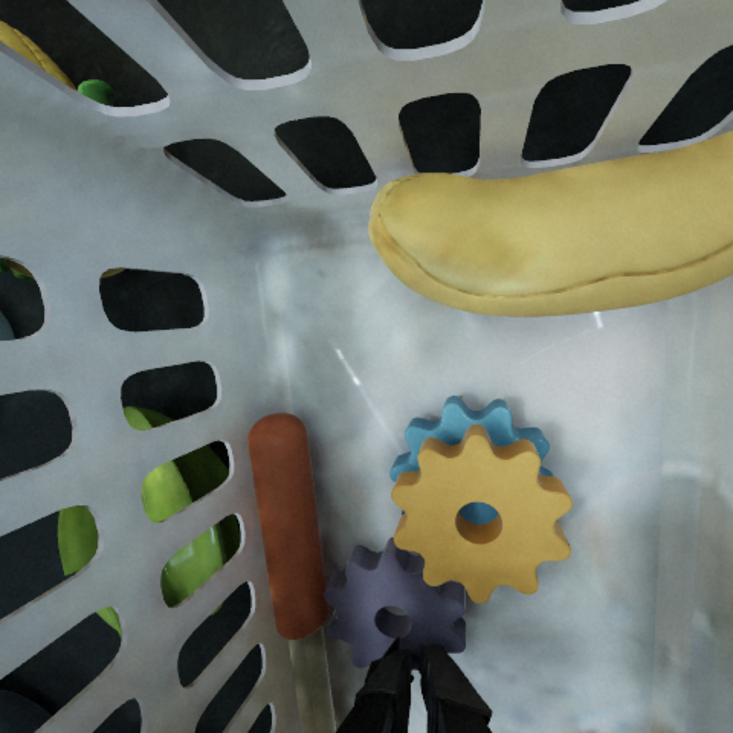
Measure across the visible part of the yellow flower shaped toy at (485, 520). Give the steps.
Physical span: about 5.3 cm
Edges: (421, 442), (539, 585)
Apparent span = sqrt((539 - 421)^2 + (585 - 442)^2) = 185 px
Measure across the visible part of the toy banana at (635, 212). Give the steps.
Physical span: about 3.1 cm
Edges: (625, 157), (653, 302)
Apparent span = sqrt((653 - 625)^2 + (302 - 157)^2) = 148 px
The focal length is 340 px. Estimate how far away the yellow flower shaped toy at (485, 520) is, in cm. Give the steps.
Distance from the camera = focal length * physical span / apparent span = 340 * 5.3 / 185 = 9.7 cm
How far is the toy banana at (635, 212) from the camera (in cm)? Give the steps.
Distance from the camera = focal length * physical span / apparent span = 340 * 3.1 / 148 = 7.1 cm
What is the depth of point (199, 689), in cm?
9.8
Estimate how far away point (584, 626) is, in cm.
12.0
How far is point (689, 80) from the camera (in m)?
0.095
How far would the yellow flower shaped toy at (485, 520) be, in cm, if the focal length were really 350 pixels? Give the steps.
Distance from the camera = focal length * physical span / apparent span = 350 * 5.3 / 185 = 10.0 cm
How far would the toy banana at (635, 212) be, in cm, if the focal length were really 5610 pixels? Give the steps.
Distance from the camera = focal length * physical span / apparent span = 5610 * 3.1 / 148 = 117.5 cm
